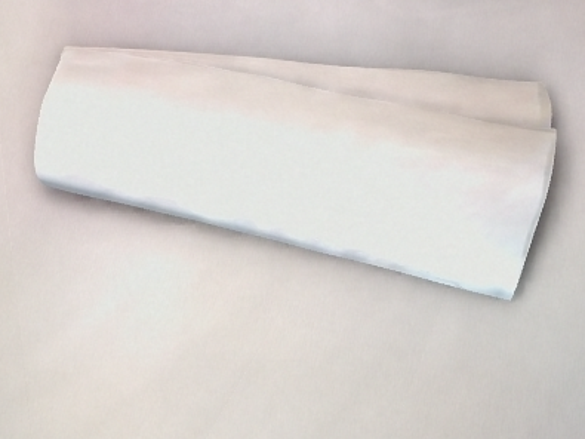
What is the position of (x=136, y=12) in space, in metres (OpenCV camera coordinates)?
(-0.079, -0.105, 0.518)

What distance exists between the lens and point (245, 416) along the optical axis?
45.2 cm

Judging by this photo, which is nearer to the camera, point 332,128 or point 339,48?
point 332,128

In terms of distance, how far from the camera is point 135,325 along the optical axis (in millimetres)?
467

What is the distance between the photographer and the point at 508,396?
1.483ft

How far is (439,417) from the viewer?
0.450 metres

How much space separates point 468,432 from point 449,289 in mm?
65

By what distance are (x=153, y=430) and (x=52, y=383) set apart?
0.052m

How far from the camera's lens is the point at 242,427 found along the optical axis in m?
0.451

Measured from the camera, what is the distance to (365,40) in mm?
509

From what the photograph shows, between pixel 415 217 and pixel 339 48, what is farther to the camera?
pixel 339 48

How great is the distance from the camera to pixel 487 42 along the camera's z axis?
1.664ft

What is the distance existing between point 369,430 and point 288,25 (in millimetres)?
205

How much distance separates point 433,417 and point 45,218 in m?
0.204

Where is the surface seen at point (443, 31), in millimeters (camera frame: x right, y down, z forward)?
(75, -94, 510)

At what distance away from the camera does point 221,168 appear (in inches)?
18.39
